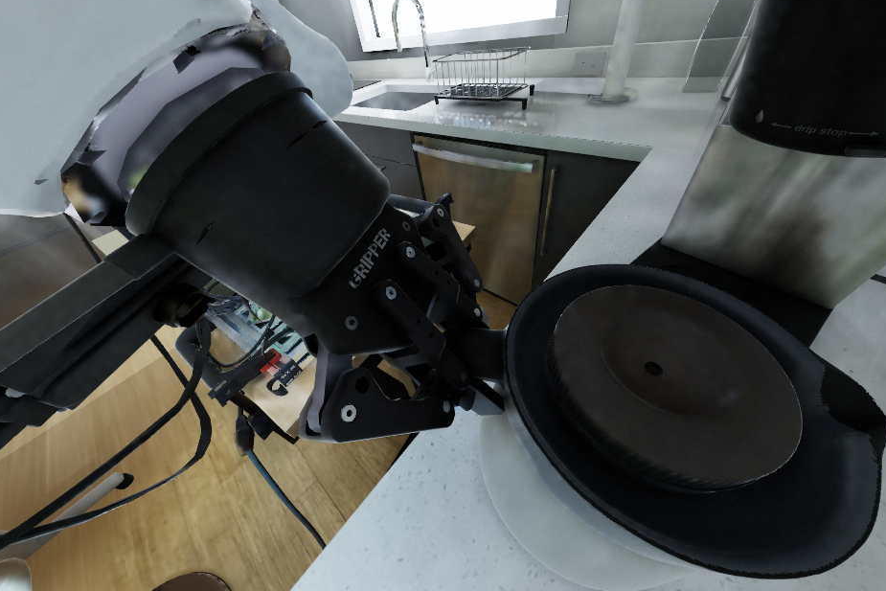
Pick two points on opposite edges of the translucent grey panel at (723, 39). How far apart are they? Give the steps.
Real size ≈ 10.6 cm
Endpoints: (702, 30), (739, 46)
Apparent size = √((739 − 702)² + (46 − 30)²) = 40 px
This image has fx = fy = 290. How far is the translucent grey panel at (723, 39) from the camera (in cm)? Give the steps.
Distance = focal length × real size / apparent size = 290 × 10.6 / 40 = 76.8 cm
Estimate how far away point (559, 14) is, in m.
1.169
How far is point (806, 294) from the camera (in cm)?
30.2
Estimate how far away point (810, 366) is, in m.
0.122
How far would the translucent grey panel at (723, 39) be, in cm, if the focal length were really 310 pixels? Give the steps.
Distance = focal length × real size / apparent size = 310 × 10.6 / 40 = 82.2 cm
